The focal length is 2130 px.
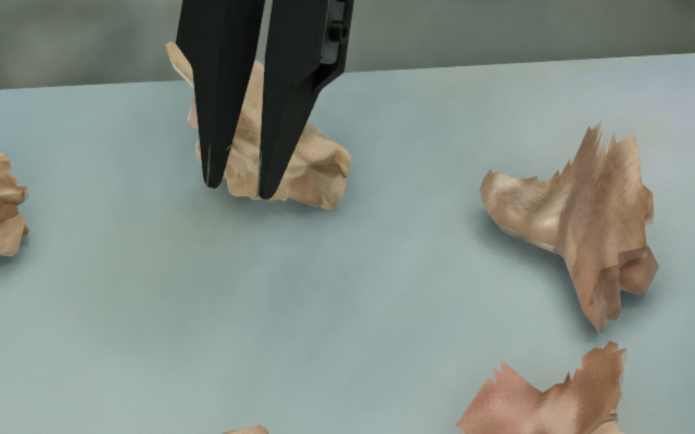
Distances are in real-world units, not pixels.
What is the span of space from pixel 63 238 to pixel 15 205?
0.068 ft

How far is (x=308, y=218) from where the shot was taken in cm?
62.9

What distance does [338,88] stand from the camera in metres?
0.674

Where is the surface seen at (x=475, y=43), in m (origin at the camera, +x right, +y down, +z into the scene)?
(0.042, -0.057, 0.697)

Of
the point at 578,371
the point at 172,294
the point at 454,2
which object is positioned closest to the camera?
the point at 578,371

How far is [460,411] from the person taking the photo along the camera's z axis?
562 millimetres

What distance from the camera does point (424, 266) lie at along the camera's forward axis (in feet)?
1.989

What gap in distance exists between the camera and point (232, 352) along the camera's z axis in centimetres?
59.2

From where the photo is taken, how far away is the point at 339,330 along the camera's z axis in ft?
1.943

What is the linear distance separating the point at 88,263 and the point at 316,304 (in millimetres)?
74

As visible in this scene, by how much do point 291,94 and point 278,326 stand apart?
9.8cm

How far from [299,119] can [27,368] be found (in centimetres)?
12.5

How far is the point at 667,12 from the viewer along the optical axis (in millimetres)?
694

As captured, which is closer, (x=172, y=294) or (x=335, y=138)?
(x=172, y=294)

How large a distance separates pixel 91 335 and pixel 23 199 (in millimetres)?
49

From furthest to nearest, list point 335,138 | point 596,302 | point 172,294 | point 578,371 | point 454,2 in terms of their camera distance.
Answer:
point 454,2 → point 335,138 → point 172,294 → point 596,302 → point 578,371

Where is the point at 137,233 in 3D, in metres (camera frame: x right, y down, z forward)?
(-0.063, 0.005, 0.636)

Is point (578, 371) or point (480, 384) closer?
point (578, 371)

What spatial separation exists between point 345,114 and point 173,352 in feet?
0.355

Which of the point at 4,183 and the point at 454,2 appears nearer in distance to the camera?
the point at 4,183

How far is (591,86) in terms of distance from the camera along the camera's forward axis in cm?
65.5

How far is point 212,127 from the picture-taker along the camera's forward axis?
0.528 m

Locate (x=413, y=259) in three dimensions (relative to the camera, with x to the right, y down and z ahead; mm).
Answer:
(19, 12, 609)
